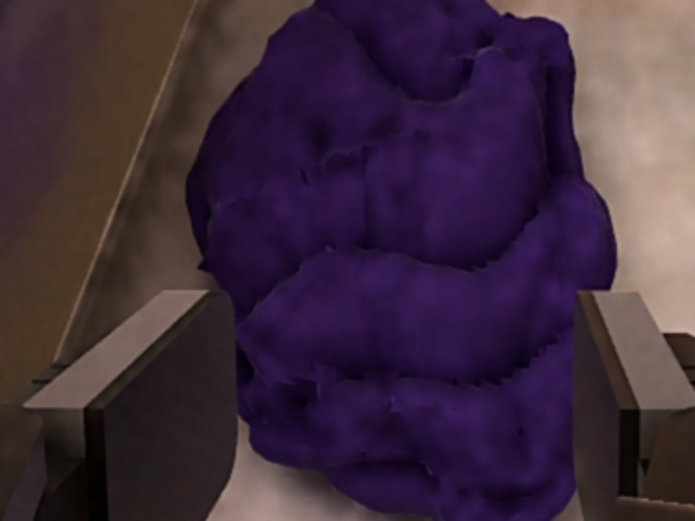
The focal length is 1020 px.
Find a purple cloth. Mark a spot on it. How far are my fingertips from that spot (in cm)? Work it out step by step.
Where the fingertips would meet: at (399, 393), depth ≈ 11.2 cm
Purple cloth: at (361, 146), depth ≈ 29.2 cm
Ahead = object depth - fingertip depth = 29.2 - 11.2 = 18.0 cm
Right of the fingertips ≈ -2.7 cm
Down from the fingertips ≈ -2.4 cm
Distance = √(ahead² + right² + down²) = √(18.0² + (-2.7)² + (-2.4)²) = 18.4 cm
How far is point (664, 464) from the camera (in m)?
0.07
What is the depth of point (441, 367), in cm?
26.6
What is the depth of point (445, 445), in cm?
25.6
